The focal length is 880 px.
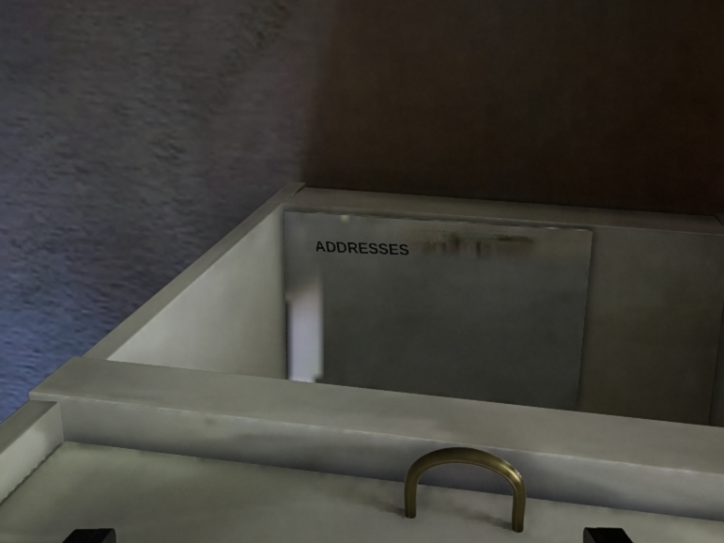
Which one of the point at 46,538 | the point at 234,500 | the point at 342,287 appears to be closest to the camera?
the point at 46,538

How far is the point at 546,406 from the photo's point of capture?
2.720 feet

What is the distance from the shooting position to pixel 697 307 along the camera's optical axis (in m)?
0.776

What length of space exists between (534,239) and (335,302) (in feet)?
0.642

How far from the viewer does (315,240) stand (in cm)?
81.9

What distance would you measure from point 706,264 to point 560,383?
169mm

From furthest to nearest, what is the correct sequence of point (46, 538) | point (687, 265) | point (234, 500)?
point (687, 265) > point (234, 500) > point (46, 538)

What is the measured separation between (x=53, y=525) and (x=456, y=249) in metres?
0.484

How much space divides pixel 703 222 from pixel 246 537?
1.886 ft

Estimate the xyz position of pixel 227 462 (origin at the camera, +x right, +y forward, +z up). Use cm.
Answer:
(-6.5, 43.2, -9.3)

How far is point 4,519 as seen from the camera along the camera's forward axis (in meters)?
0.387

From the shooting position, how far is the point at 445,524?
38.8 centimetres

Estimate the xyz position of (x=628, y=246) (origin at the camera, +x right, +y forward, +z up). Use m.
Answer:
(0.234, 0.770, 0.022)

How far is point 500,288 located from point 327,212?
0.174 meters

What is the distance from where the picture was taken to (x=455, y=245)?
79.5cm

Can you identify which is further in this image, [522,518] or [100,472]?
[100,472]

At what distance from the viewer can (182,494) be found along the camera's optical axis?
16.00 inches

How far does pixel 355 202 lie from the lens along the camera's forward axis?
830mm

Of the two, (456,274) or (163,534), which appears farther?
(456,274)

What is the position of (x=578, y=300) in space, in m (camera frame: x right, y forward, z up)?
(0.194, 0.789, -0.026)

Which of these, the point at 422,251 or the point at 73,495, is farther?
the point at 422,251

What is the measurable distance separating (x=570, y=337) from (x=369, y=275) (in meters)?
0.192

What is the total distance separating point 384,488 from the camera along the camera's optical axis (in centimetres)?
41.4
